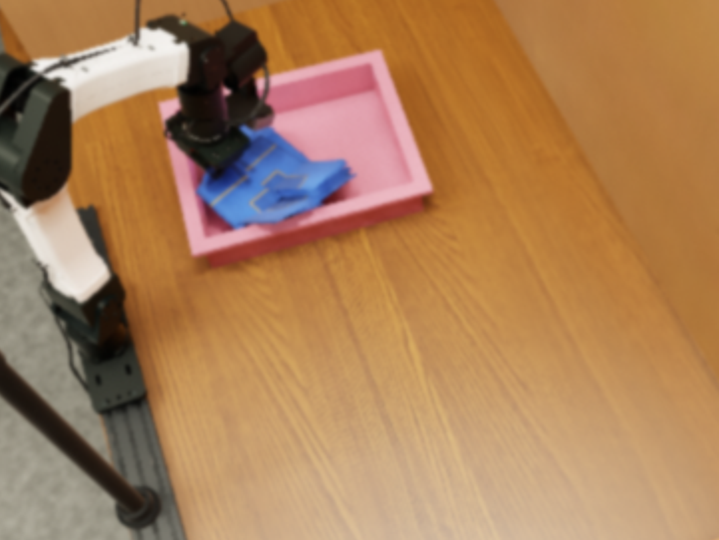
Find the distance between pixel (708, 176) and the camera. Report lengths in feet. Number only.
Answer:
3.6
Next, the distance between the denim trousers seen at (281, 178) and pixel (710, 485). Report lengths in feet. Number only.
Answer:
2.5
If you measured from the camera, how much farther would pixel (281, 64) be than pixel (471, 327)? Report lengths in feet. Number only.
Answer:
0.9
How far does the denim trousers seen at (281, 178) lie from the point of view of this shot? Report lengths in feet. Number only.
Answer:
4.8
whether pixel (116, 311) is farther from the viewer than pixel (564, 114)
Answer:
No.
checking depth order, pixel (710, 485) or pixel (548, 164) nearer the camera?
Answer:
pixel (710, 485)
